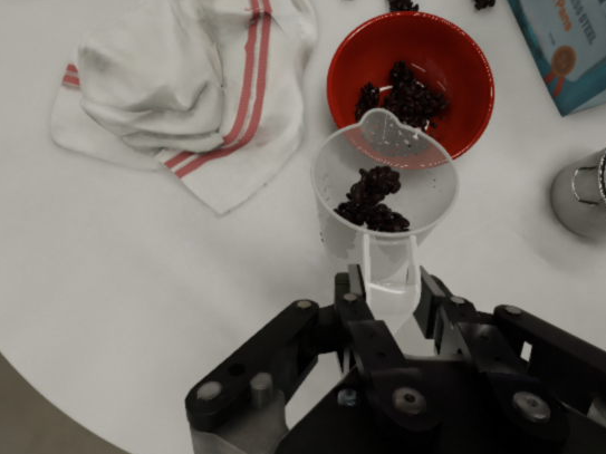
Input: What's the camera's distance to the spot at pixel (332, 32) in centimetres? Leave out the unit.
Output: 36.6
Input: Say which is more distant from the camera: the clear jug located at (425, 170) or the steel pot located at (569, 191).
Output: steel pot
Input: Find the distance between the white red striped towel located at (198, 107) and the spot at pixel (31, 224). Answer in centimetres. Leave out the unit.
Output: 22.8
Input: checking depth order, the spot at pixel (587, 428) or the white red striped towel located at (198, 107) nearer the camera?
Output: spot at pixel (587, 428)
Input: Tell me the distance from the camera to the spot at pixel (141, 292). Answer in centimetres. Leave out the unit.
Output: 33.1
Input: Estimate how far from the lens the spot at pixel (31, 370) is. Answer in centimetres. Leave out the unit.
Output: 32.5
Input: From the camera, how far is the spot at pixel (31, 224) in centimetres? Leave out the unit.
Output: 34.9
